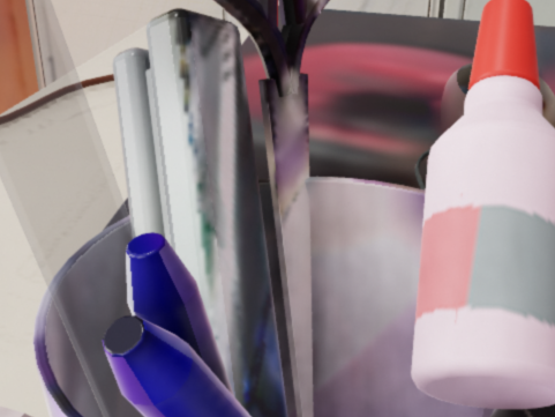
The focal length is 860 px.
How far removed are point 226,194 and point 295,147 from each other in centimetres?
3.7

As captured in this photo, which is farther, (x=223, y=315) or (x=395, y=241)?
(x=395, y=241)

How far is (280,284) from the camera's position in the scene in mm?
244

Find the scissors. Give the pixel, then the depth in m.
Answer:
(290, 97), 0.223 m

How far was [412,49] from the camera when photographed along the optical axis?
1.865ft

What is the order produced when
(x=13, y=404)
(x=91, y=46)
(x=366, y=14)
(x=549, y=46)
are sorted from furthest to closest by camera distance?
(x=91, y=46) → (x=366, y=14) → (x=549, y=46) → (x=13, y=404)

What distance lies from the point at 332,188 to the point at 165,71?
0.058m

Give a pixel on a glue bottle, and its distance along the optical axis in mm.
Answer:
(488, 198), 172 mm

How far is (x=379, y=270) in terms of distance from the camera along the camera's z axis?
0.785ft

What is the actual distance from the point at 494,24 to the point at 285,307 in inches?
3.68

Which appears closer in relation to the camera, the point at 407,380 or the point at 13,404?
the point at 407,380

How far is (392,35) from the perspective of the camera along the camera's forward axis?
596mm

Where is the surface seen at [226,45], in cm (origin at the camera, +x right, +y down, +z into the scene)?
(-1.2, -3.8, 20.7)

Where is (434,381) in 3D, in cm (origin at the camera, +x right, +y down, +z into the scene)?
(3.1, 3.4, 16.8)

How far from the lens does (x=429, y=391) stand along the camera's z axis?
17.5 cm

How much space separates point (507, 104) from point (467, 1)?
1.352 meters

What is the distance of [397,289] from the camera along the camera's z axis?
0.785ft

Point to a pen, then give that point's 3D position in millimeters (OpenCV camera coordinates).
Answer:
(159, 359), at (-13, 16, 93)

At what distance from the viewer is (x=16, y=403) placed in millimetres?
294

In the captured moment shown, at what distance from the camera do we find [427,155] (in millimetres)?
407
